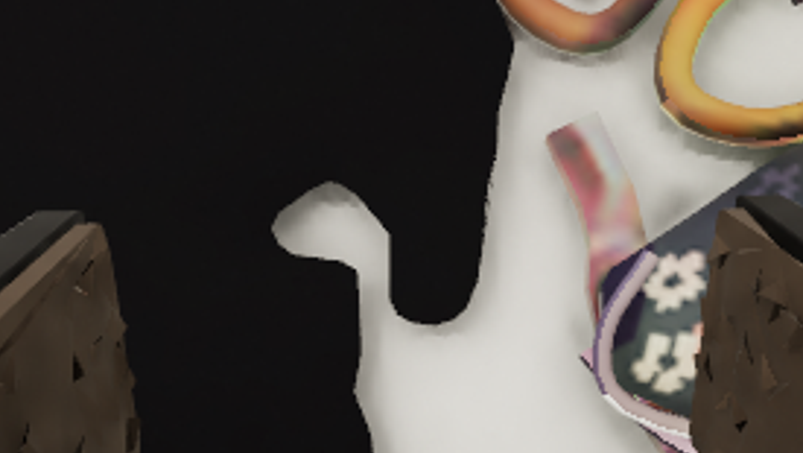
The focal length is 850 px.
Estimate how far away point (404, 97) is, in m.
0.201
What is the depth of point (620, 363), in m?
0.185
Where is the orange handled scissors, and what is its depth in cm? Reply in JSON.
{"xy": [737, 130], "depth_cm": 19.7}
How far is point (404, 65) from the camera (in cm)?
20.0
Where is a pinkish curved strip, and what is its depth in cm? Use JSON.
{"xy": [608, 200], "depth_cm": 19.9}
